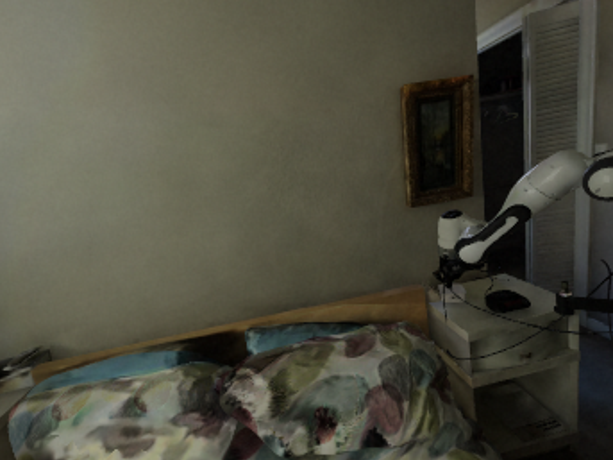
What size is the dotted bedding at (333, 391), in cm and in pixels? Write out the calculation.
True size ≈ 73.9 cm
Edge pixels: (220, 403), (434, 381)
Apparent size = √((434 − 220)² + (403 − 381)²) = 215 px
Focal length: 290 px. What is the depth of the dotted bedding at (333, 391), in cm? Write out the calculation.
Depth = focal length × true size ÷ apparent size = 290 × 73.9 ÷ 215 = 99.7 cm
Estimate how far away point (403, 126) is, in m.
1.252
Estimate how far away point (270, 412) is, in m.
0.973
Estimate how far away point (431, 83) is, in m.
1.186
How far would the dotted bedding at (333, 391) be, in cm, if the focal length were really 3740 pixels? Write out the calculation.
Depth = focal length × true size ÷ apparent size = 3740 × 73.9 ÷ 215 = 1285.5 cm
